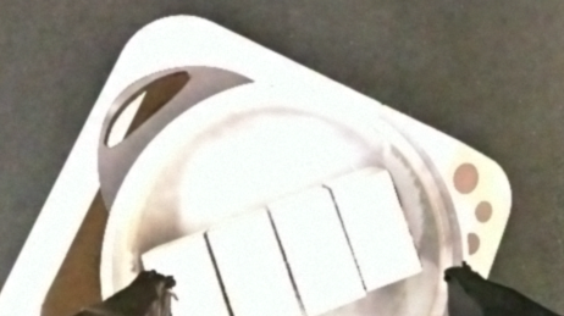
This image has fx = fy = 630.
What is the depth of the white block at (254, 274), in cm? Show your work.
Actual size ≈ 2.1 cm
Edges: (223, 285), (285, 264)
Apparent size = √((285 − 223)² + (285 − 264)²) = 65 px
Distance = focal length × actual size / apparent size = 630 × 2.1 / 65 = 20.4 cm
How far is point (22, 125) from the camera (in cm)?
27.0
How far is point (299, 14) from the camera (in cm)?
29.4
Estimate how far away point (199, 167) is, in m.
0.24
